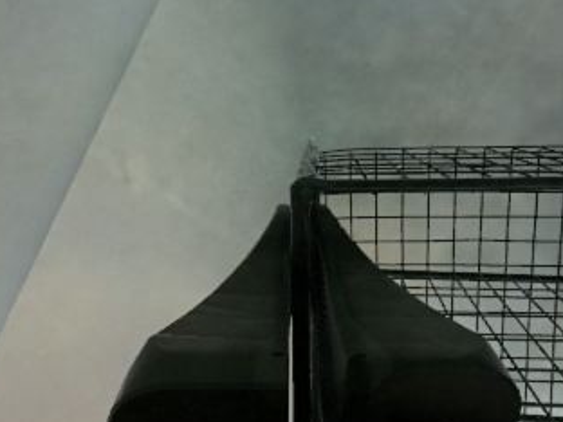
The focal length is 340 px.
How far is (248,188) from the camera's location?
10.37 inches

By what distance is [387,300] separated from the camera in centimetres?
6.9

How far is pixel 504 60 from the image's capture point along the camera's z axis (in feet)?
0.67

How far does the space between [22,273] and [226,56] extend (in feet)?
0.81

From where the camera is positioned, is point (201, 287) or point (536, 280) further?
point (201, 287)

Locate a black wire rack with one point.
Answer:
[305,417]

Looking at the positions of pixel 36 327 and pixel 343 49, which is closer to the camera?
pixel 343 49

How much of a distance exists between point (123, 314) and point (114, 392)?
0.07 metres

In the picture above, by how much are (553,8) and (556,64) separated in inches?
1.47

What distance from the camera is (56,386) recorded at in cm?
34.9

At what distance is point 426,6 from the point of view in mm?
200

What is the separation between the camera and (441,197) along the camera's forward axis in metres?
0.24

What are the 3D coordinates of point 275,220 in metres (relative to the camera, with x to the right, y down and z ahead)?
(-0.001, -0.001, 0.104)

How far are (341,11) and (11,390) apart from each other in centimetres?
42.7

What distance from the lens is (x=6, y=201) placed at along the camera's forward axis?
0.23 meters

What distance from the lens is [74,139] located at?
0.25 m

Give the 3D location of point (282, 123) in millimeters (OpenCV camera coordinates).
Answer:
(2, -72, 243)

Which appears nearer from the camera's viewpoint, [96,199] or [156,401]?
[156,401]
